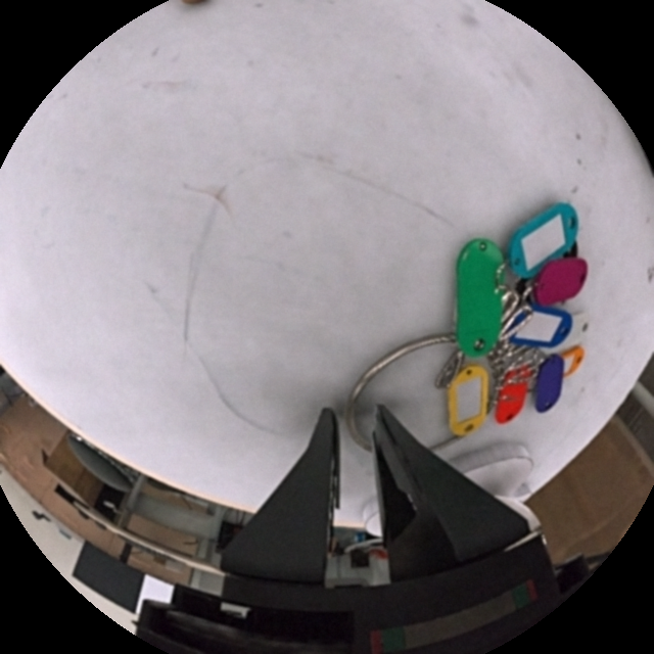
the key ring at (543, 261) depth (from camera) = 74 millimeters
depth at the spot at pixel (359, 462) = 138 millimeters
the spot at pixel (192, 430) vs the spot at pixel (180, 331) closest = the spot at pixel (180, 331)
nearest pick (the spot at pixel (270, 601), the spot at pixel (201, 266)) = the spot at pixel (270, 601)
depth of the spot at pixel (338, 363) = 102 millimeters
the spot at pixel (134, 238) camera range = 75 millimeters
